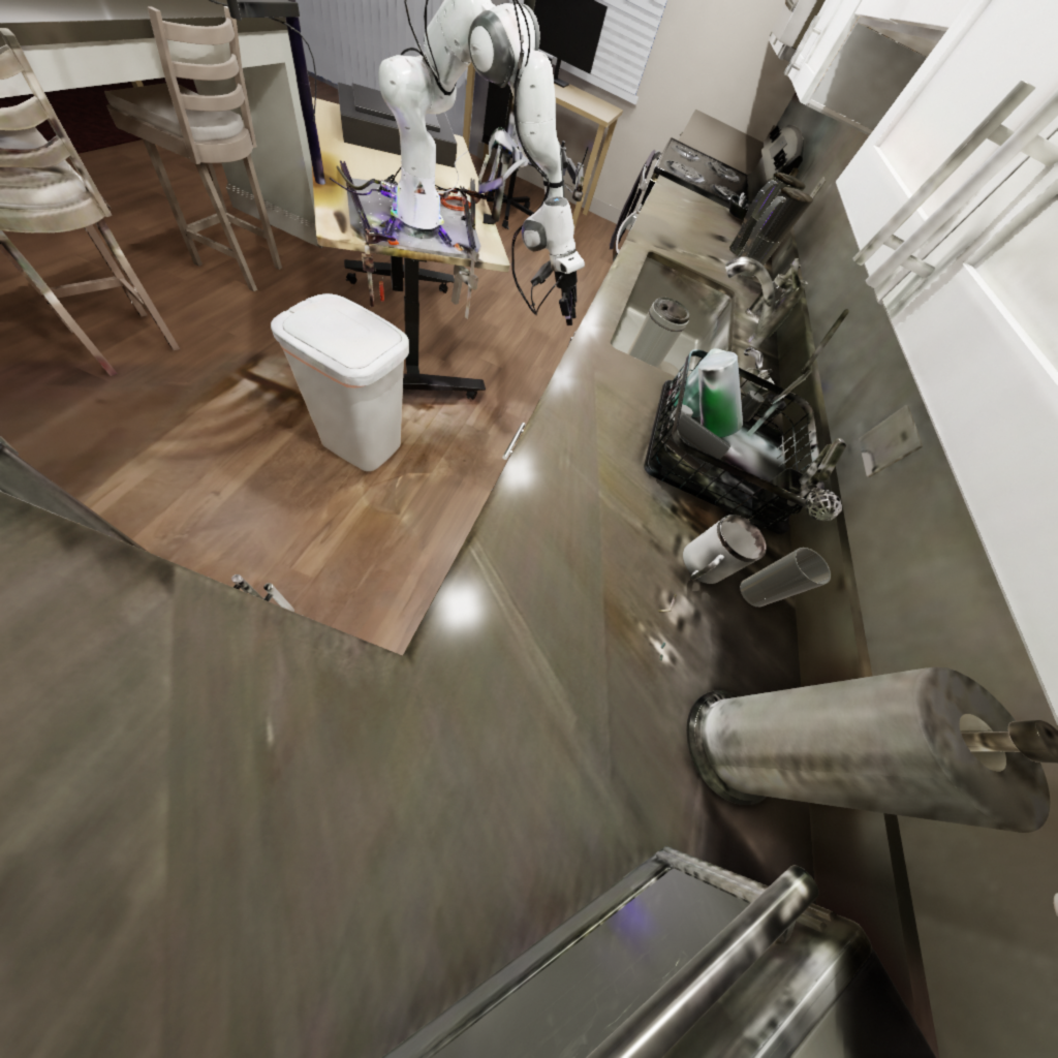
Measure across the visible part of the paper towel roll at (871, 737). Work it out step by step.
True size ~ 13.1 cm
Endpoints: (865, 809), (878, 675)
Size in pixels = sqrt((878 - 865)**2 + (809 - 675)**2) = 135 px
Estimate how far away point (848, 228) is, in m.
1.208
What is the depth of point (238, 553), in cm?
139.5
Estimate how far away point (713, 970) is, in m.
0.214
